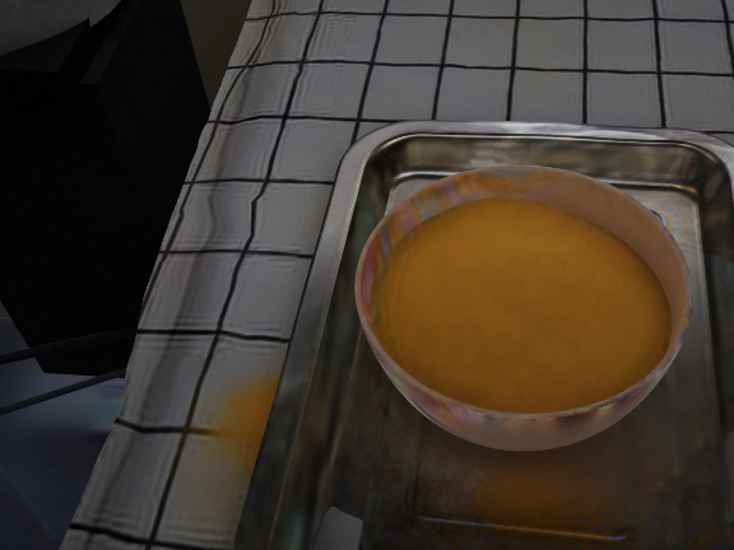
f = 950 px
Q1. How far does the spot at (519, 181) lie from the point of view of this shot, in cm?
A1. About 37.2 centimeters.

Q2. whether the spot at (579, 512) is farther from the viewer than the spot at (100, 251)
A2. No.

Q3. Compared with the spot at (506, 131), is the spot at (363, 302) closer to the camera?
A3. Yes.

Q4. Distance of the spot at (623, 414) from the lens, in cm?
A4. About 31.2 centimeters.

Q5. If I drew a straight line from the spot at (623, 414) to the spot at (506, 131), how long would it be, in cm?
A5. About 17.7 centimeters.

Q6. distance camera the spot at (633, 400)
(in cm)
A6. About 30.3 centimeters.

